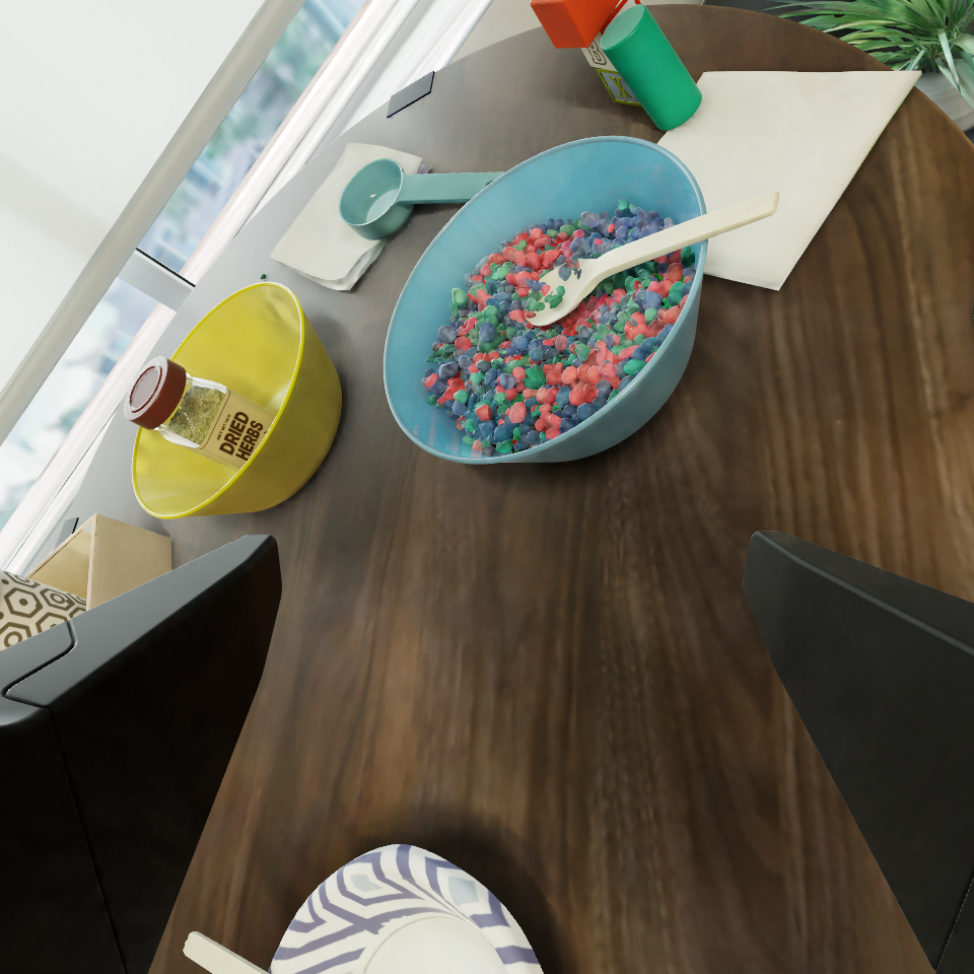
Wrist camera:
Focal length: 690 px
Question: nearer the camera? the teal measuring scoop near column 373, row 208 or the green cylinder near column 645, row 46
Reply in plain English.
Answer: The green cylinder is nearer the lens.

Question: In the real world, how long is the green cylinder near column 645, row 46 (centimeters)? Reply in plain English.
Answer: Best guess, 6.5 cm.

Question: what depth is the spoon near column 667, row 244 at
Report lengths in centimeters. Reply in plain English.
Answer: Somewhere near 28.5 cm.

